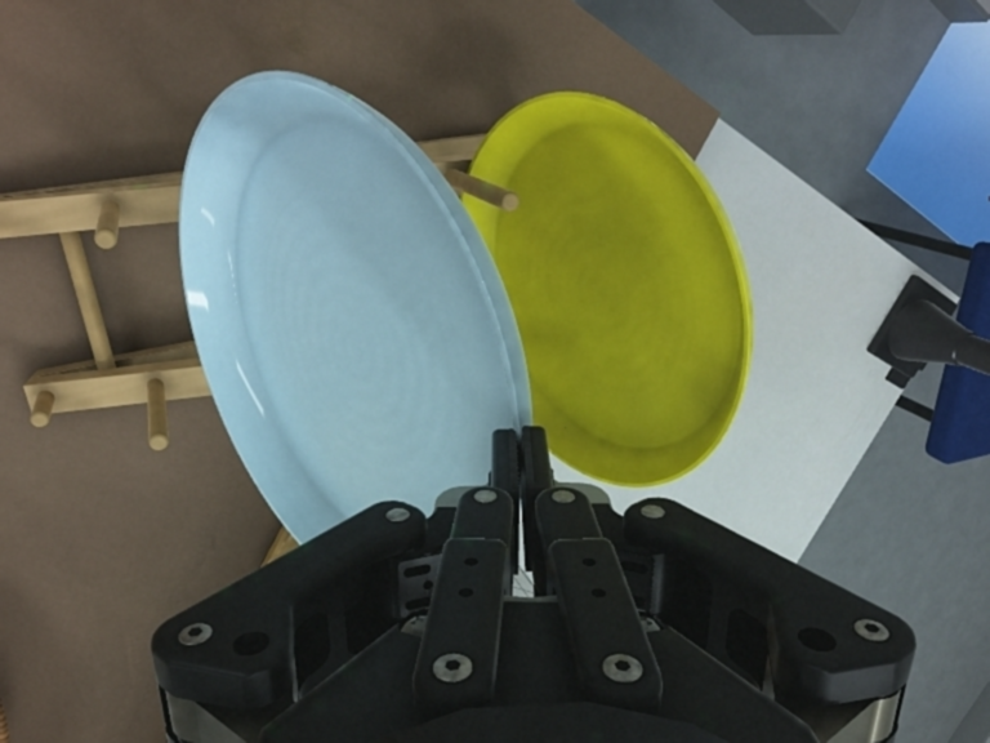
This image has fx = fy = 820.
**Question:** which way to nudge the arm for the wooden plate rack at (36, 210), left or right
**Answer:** Should be left.

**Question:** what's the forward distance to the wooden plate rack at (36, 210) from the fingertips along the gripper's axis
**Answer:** Around 207 millimetres forward.

